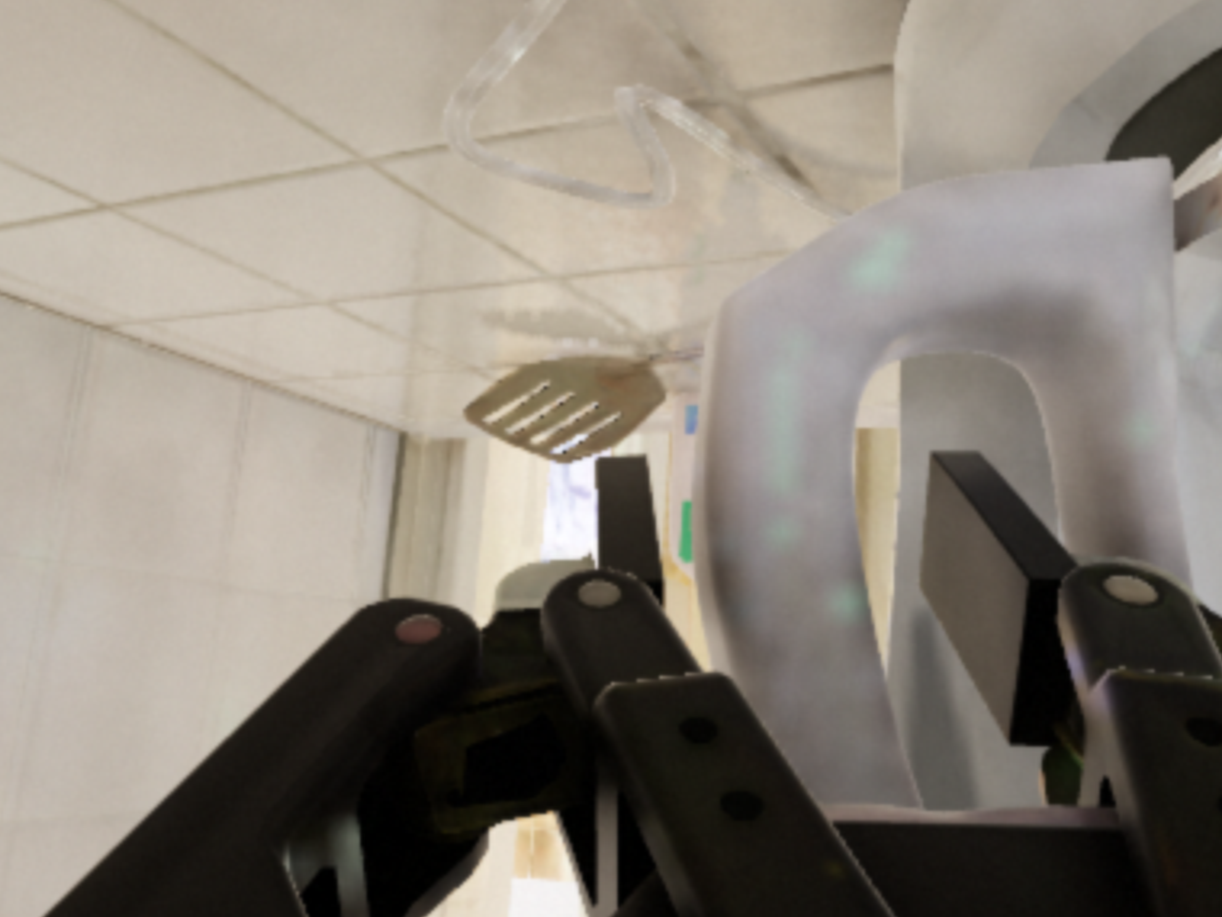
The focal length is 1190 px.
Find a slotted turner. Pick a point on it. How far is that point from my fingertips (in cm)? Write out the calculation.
Where the fingertips would meet: pixel (785, 513), depth ≈ 16.8 cm
Slotted turner: pixel (631, 378), depth ≈ 54.7 cm
Forward = object depth - fingertip depth = 54.7 - 16.8 = 37.9 cm
Right of the fingertips ≈ 1.5 cm
Down from the fingertips ≈ -1.2 cm
Straight-line distance = sqrt(forward^2 + right^2 + down^2) = sqrt(37.9^2 + 1.5^2 + (-1.2)^2) = 37.9 cm
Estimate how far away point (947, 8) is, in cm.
19.2
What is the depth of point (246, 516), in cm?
64.6
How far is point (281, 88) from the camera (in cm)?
30.7
